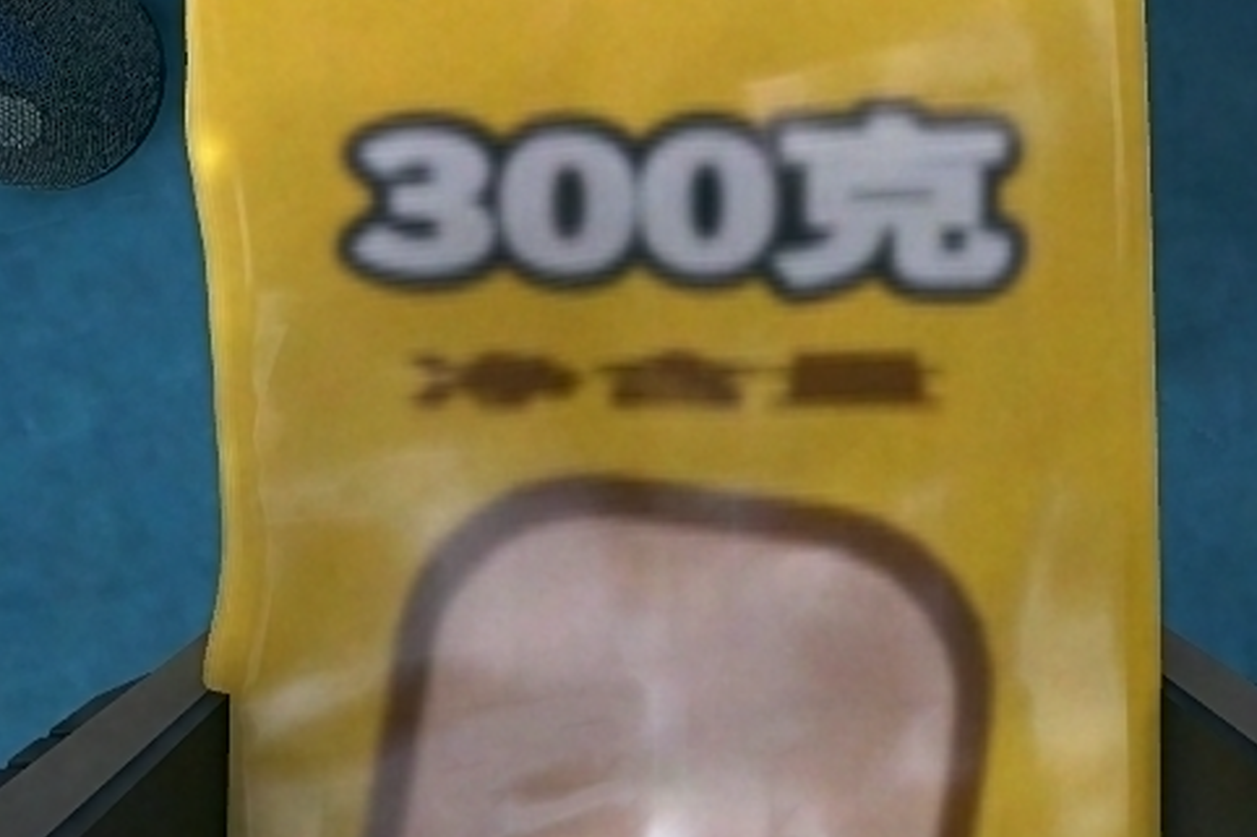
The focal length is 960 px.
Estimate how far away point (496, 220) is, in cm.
6.0
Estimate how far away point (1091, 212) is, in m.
0.060
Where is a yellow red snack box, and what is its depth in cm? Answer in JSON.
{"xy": [786, 40], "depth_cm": 6.0}
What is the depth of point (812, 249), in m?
0.060
